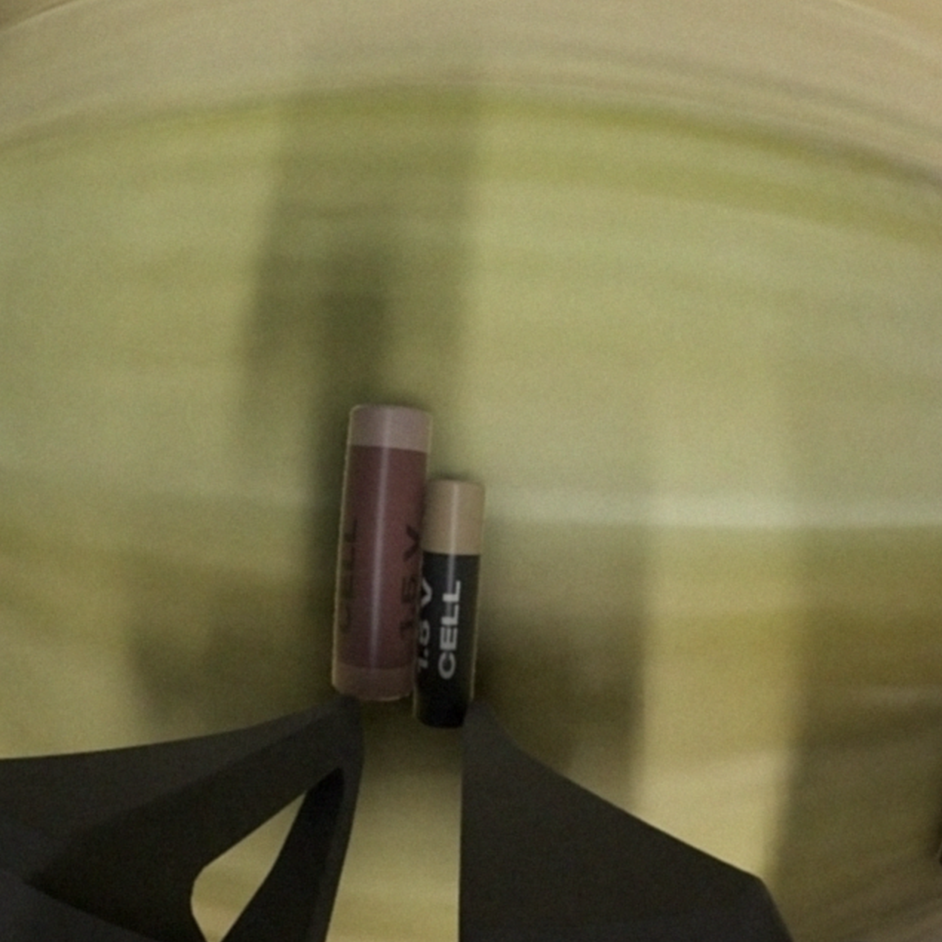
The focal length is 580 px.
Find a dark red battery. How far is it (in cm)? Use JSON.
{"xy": [370, 669], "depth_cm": 8.7}
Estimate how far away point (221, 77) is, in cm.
11.8
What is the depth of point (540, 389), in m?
0.11
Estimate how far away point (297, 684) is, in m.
0.10
